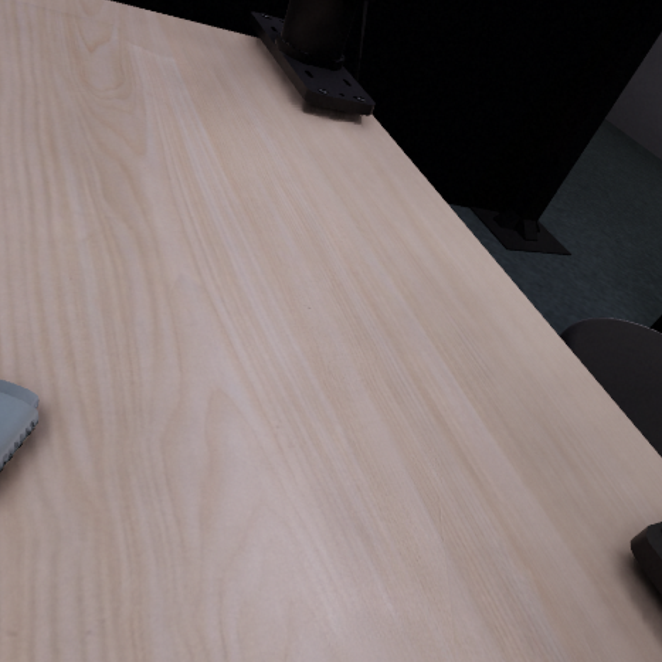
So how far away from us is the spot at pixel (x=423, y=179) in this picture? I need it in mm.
About 501 millimeters.
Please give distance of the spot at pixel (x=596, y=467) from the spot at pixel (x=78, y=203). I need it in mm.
About 303 millimeters.
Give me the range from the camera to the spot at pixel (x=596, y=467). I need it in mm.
About 290 millimeters.
